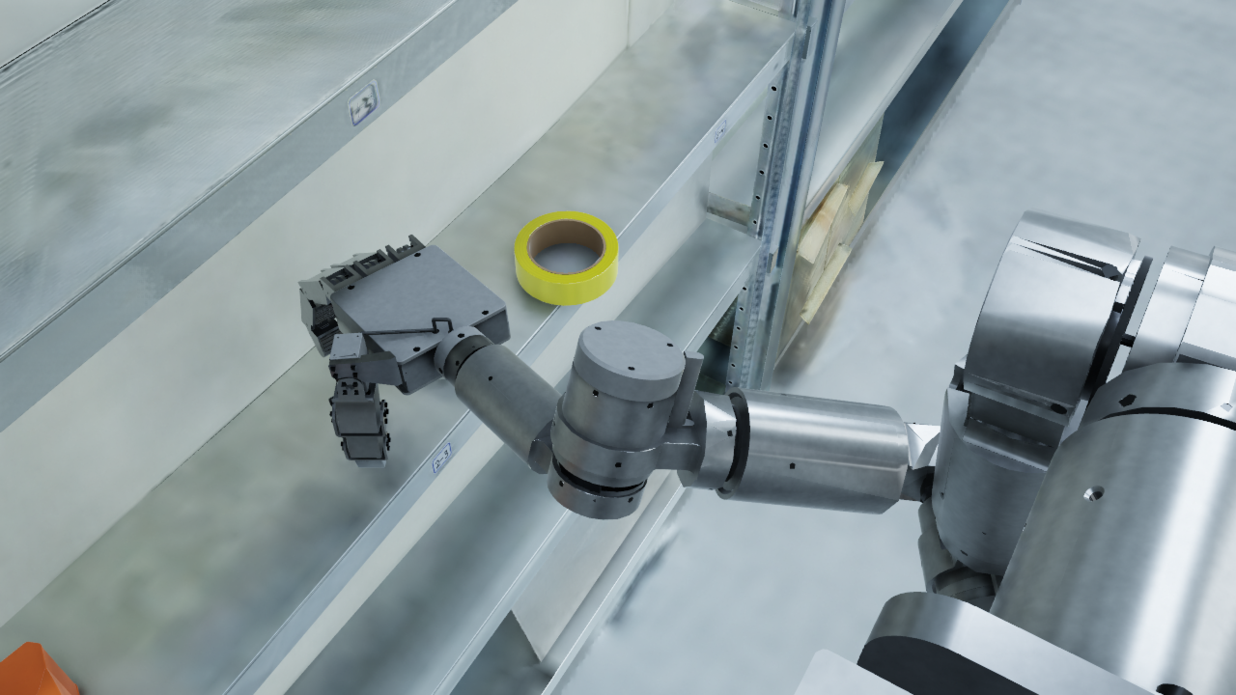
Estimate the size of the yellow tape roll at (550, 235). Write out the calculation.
Physical span ≈ 10.3 cm
Opposite edges: (514, 262), (617, 254)
Apparent span = √((617 - 514)² + (262 - 254)²) = 103 px
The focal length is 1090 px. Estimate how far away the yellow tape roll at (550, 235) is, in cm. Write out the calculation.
Depth = focal length · physical span / apparent span = 1090 · 10.3 / 103 = 109.0 cm
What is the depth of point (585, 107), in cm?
129.8
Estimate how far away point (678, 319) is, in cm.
160.8
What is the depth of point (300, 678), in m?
1.242
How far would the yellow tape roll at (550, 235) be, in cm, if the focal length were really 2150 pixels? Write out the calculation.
Depth = focal length · physical span / apparent span = 2150 · 10.3 / 103 = 215.0 cm
